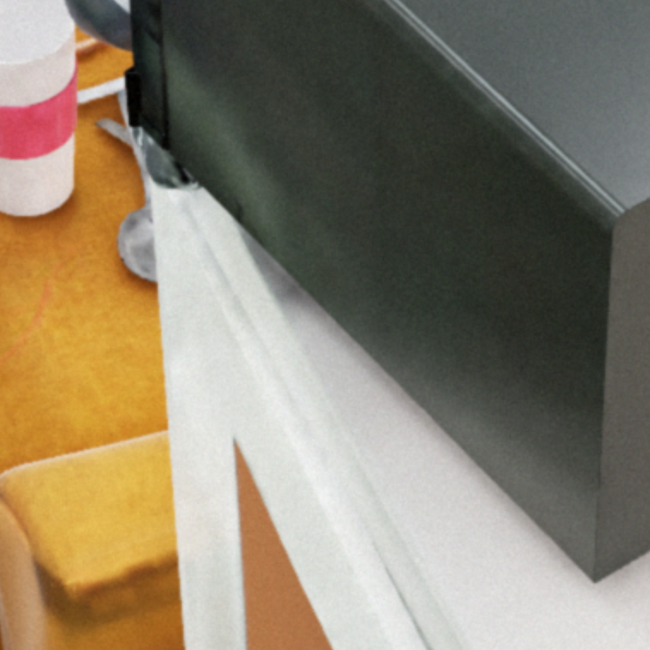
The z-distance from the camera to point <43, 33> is 10.5 feet.
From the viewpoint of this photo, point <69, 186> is 10.7 feet away.
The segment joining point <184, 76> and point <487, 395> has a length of 0.9 feet.
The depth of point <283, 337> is 7.6 feet.
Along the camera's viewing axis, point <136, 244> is 10.5 feet out.
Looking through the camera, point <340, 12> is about 6.9 feet away.
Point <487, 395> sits 7.1 feet from the camera.
